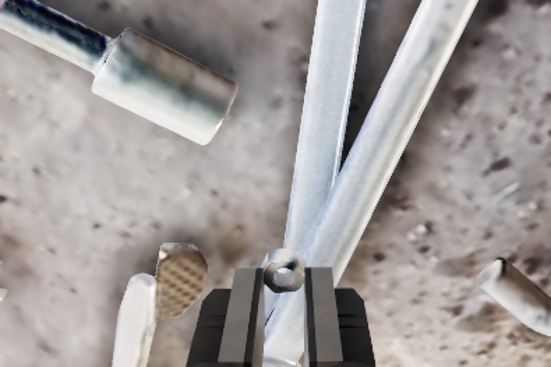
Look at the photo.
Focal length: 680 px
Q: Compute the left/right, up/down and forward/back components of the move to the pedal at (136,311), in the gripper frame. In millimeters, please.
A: It's 54 millimeters left, 46 millimeters down and 69 millimeters forward.
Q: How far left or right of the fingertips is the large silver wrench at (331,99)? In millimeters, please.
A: That's 14 millimeters right.
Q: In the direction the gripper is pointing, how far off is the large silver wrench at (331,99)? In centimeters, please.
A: 5.4 centimeters.
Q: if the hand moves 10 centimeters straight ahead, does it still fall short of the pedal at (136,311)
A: nope
